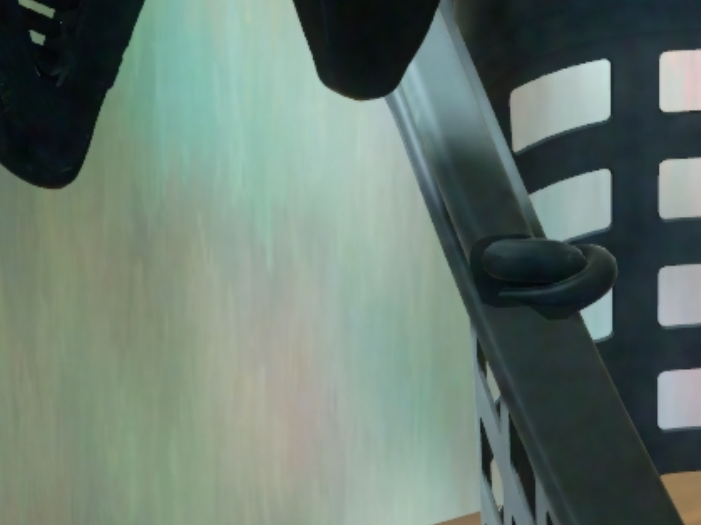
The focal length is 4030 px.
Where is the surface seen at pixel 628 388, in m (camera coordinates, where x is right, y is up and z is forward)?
(0.056, -0.025, 0.809)

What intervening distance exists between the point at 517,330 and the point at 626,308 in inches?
7.37

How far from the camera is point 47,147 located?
22.82 inches

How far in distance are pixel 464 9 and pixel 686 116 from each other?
0.068 meters

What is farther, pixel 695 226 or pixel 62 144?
pixel 695 226

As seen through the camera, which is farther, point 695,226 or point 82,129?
point 695,226

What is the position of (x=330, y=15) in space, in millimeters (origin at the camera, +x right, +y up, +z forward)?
(-3, 33, 538)

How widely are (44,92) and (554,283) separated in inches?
3.72

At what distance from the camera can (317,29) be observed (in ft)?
1.767

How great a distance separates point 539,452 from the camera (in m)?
0.586

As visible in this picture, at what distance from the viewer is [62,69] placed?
23.06 inches

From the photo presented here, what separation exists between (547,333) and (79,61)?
8.6cm

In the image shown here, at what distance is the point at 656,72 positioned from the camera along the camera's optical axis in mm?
786

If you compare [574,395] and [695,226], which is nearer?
[574,395]

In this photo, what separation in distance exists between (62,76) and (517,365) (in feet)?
0.271

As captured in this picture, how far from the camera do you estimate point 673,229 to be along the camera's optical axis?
799 mm

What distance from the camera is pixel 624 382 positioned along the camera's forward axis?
80.8 cm

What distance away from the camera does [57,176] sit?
58.2cm

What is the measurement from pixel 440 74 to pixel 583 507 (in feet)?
0.426

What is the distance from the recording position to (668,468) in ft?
2.688

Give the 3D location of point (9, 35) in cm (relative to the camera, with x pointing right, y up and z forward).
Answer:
(-4.9, 3.3, 57.8)
